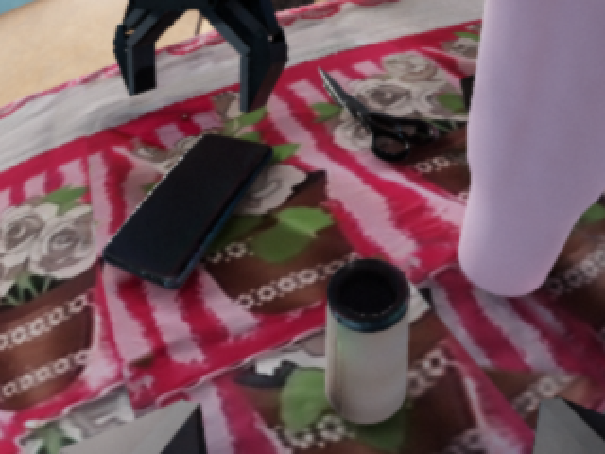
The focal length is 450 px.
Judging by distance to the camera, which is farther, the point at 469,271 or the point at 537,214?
the point at 469,271

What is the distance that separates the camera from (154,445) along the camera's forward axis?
0.292ft

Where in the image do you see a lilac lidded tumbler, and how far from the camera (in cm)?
[535, 173], 18.5 cm

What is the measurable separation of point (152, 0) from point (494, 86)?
0.225 metres

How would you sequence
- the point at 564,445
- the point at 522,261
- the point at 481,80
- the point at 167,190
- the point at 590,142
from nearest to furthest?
the point at 564,445 < the point at 590,142 < the point at 481,80 < the point at 522,261 < the point at 167,190

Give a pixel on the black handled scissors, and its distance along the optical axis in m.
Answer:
(348, 104), 0.430 m

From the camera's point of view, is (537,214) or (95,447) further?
(537,214)

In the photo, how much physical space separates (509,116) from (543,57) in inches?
1.37

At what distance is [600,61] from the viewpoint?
13.5cm

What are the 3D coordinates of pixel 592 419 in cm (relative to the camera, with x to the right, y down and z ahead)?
(6.8, 4.9, 8.6)

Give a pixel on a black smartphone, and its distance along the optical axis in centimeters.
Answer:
(220, 176), 36.7 centimeters

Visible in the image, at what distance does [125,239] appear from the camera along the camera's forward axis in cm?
32.8

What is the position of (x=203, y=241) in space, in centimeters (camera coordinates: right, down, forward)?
(-7.2, 1.1, 32.1)

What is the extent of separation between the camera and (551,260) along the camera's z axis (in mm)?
244

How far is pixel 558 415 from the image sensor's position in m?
0.091

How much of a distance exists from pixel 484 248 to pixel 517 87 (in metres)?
0.114

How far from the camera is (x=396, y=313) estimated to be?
0.159 metres

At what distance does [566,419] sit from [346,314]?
0.286ft

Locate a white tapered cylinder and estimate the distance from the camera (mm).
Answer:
(369, 301), 194 mm

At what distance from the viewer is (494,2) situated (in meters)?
0.159

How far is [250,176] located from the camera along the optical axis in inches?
14.31
